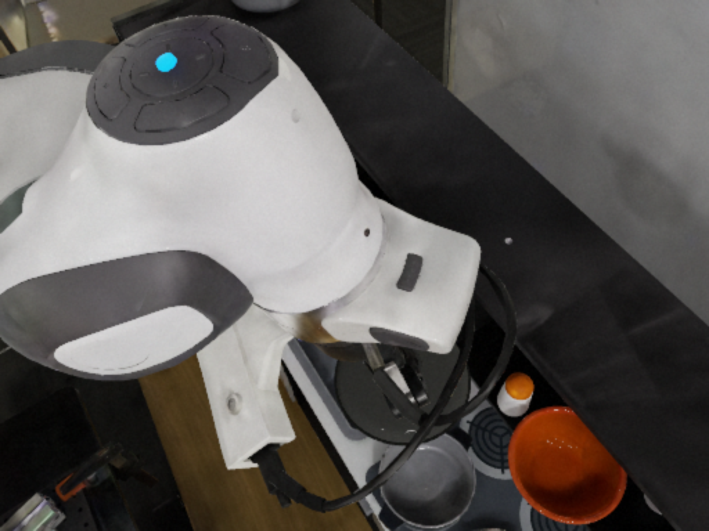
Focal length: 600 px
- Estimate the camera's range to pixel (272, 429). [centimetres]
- 32.8 cm
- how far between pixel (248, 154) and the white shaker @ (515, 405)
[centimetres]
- 50.2 cm
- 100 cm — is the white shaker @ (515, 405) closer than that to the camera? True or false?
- True
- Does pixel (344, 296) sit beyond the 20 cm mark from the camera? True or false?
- True
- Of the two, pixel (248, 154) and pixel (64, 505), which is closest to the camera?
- Pixel (248, 154)
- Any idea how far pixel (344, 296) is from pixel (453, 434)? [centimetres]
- 55.7 cm
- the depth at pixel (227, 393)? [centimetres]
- 35.0 cm
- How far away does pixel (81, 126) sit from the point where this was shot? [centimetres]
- 22.4 cm
